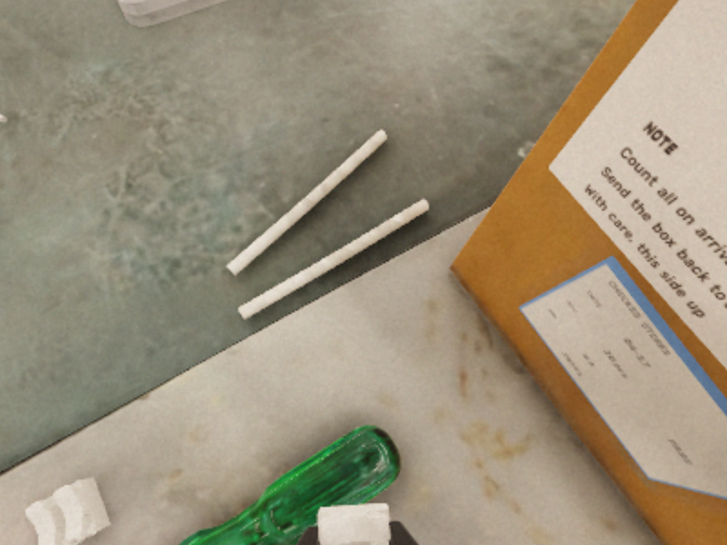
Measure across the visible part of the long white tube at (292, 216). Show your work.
True size ≈ 10.7 cm
Opposite edges: (230, 271), (385, 134)
Apparent size = √((385 - 230)² + (271 - 134)²) = 207 px
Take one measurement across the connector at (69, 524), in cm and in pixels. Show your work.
True size ≈ 2.1 cm
Opposite edges: (54, 494), (79, 543)
Apparent size = √((79 - 54)² + (543 - 494)²) = 55 px
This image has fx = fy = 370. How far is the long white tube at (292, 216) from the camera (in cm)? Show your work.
Depth = focal length · true size / apparent size = 370 · 10.7 / 207 = 19.1 cm
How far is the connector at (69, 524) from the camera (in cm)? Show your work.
Depth = focal length · true size / apparent size = 370 · 2.1 / 55 = 14.1 cm
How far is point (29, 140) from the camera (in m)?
0.198
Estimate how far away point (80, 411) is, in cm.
15.5
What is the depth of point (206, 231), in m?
0.182
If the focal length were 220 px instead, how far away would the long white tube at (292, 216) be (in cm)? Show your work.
Depth = focal length · true size / apparent size = 220 · 10.7 / 207 = 11.4 cm
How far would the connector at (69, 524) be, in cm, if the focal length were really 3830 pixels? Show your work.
Depth = focal length · true size / apparent size = 3830 · 2.1 / 55 = 146.2 cm
